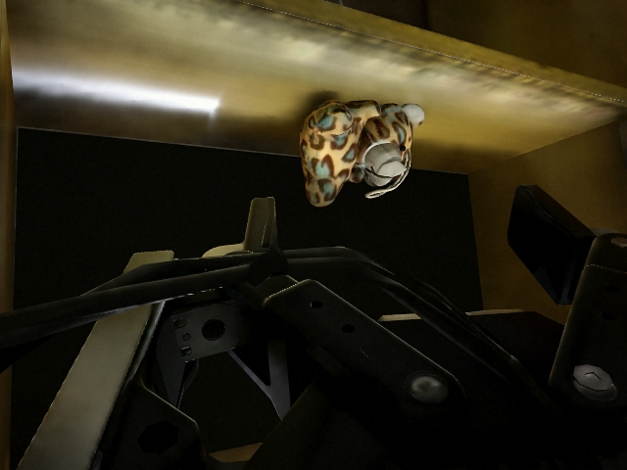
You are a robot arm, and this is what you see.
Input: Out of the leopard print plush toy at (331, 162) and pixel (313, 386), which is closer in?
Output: pixel (313, 386)
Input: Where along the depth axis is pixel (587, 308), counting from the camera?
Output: 0.088m
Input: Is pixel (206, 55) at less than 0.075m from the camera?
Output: no
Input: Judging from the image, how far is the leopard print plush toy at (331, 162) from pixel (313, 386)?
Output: 0.160m
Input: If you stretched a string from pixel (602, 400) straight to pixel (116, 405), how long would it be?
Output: 0.073m
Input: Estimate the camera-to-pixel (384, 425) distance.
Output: 0.075m
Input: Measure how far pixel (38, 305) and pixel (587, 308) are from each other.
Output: 0.087m
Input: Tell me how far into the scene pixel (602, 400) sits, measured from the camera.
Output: 0.070m
